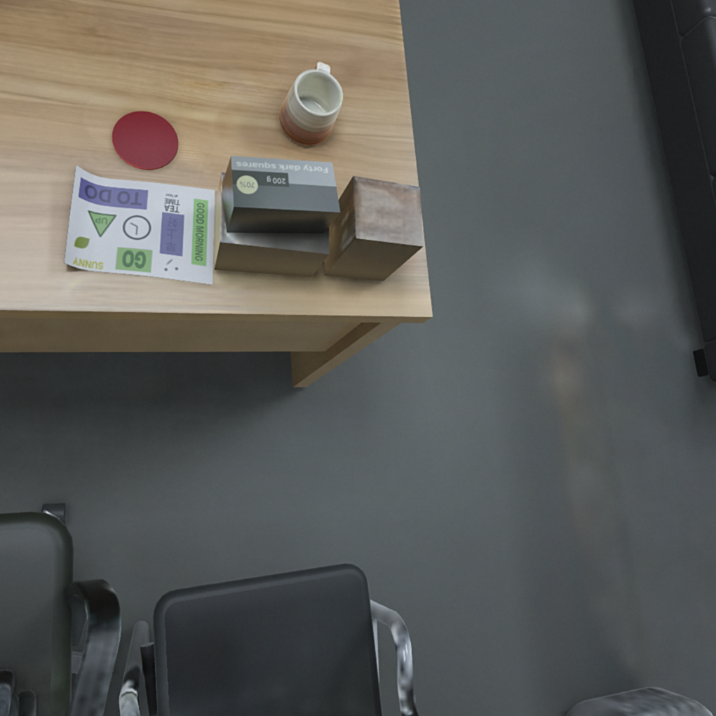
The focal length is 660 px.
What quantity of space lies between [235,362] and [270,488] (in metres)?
0.323

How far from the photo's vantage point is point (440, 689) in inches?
64.75

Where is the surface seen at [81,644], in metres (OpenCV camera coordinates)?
(-0.594, 0.617, 1.414)

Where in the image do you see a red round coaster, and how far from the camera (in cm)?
(157, 149), 92.3 cm

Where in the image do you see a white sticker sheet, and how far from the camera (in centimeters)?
[141,226], 89.3 centimeters

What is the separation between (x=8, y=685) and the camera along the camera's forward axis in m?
0.958

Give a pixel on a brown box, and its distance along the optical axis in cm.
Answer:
(383, 229), 84.9 cm

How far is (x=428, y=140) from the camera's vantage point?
6.495ft

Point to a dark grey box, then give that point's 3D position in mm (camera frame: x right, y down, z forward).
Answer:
(297,208), at (-73, -180, 794)

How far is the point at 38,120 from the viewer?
0.881 metres

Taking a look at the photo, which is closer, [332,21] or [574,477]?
[332,21]

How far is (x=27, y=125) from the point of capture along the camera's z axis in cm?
87.5

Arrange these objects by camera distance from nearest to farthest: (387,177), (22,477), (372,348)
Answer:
1. (387,177)
2. (22,477)
3. (372,348)

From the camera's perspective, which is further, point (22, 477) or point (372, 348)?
point (372, 348)

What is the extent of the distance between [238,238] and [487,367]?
1181 millimetres

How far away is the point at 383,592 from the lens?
1649 millimetres

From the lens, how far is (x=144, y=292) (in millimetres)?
879

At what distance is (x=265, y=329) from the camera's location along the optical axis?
1.180 metres

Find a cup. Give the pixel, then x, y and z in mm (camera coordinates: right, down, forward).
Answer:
(318,93), at (-59, -400, 996)

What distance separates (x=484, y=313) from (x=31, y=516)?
50.92 inches

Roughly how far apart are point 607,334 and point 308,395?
985 mm

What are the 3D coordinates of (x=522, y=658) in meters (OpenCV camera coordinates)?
(0.432, 0.791, 1.731)
